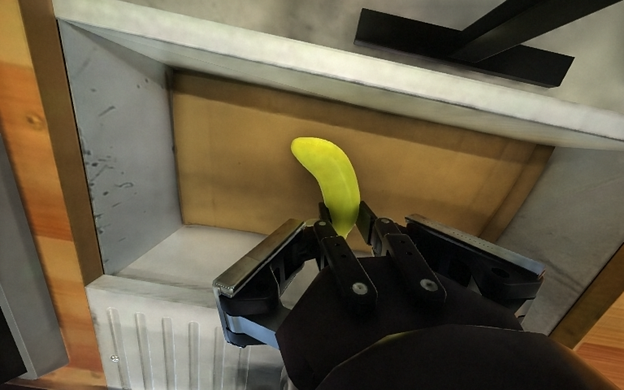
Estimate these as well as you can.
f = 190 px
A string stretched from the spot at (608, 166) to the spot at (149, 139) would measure 33 cm.
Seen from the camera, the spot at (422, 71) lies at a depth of 9 cm.
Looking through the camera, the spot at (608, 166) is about 13 cm away.
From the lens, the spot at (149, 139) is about 15 cm away.
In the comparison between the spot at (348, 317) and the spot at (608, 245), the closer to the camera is the spot at (348, 317).
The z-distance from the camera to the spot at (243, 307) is 7 cm.
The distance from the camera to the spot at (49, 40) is 9 cm.
